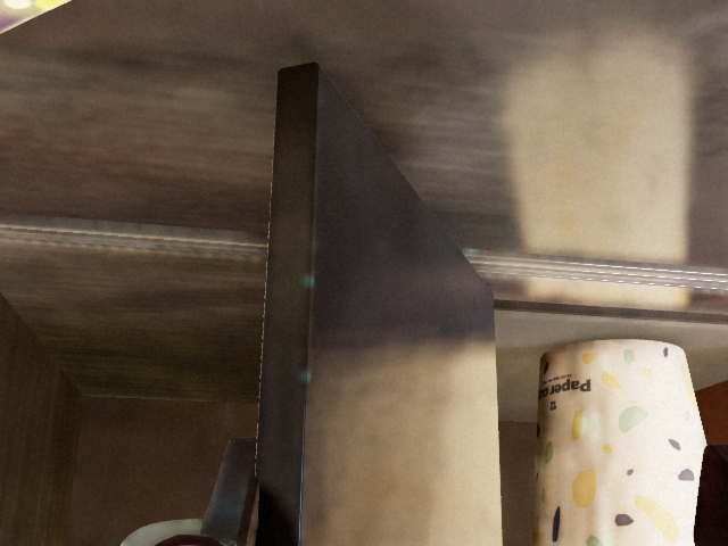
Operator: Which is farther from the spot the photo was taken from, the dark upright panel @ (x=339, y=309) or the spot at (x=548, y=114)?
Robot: spot at (x=548, y=114)
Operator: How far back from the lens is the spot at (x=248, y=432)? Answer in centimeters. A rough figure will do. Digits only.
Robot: 51
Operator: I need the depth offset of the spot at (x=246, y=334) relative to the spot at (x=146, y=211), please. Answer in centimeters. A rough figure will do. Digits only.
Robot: 11
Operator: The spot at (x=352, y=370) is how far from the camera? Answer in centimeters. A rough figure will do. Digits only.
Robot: 16
